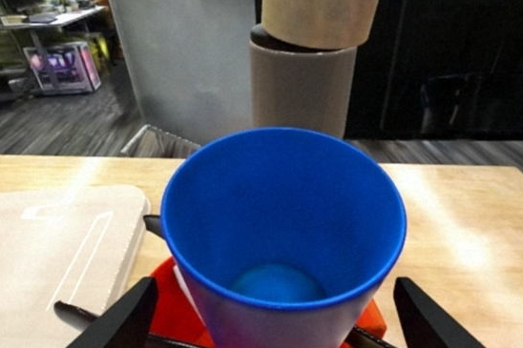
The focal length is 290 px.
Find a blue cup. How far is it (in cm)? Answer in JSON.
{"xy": [315, 235], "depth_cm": 15.5}
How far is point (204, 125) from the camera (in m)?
1.700
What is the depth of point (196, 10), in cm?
133.9
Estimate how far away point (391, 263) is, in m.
0.078
